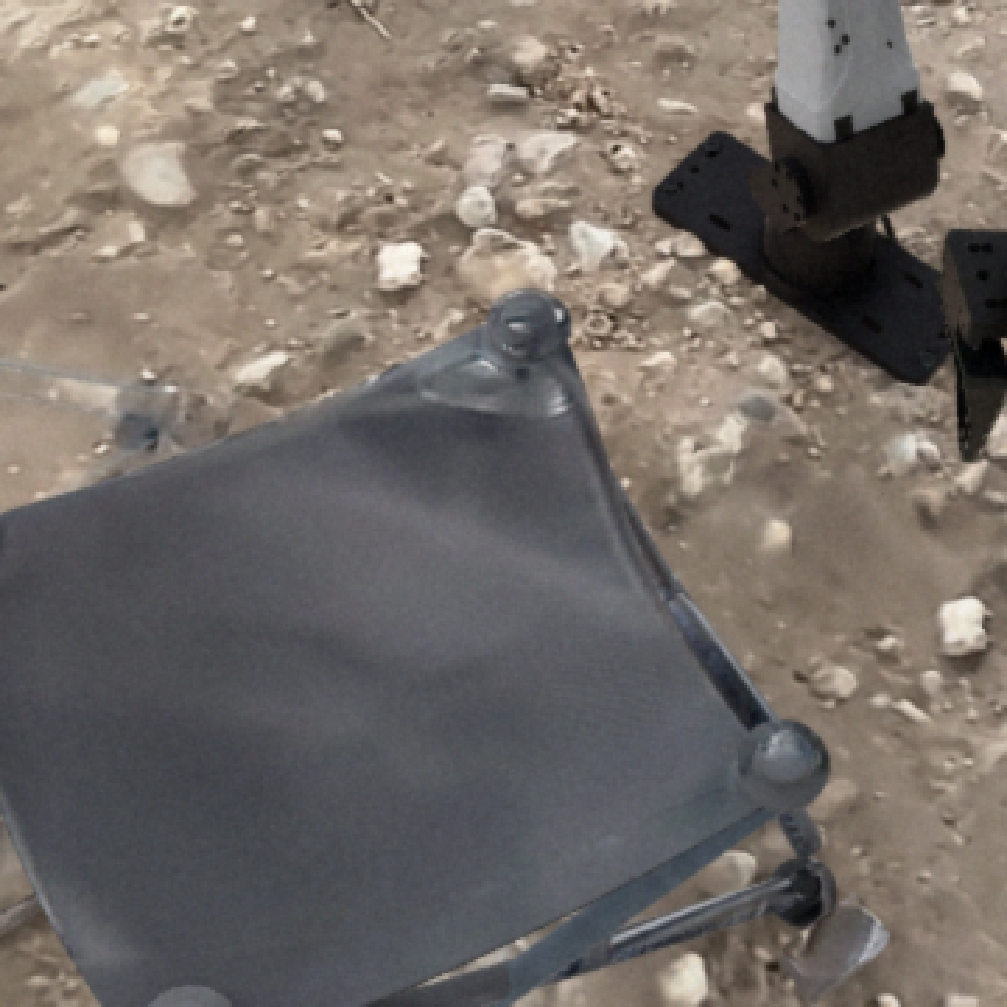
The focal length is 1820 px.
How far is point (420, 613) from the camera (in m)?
0.779
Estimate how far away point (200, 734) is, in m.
0.748
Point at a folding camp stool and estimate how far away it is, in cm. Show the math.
Pixel: (379, 611)
Opposite edges: (14, 850), (690, 596)
Size in the image = sqrt((690 - 14)^2 + (850 - 596)^2) = 722 px
Physical size ≈ 30.2 cm
Depth = focal length * physical size / size in the image = 1820 * 30.2 / 722 = 76.1 cm
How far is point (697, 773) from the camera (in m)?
0.732
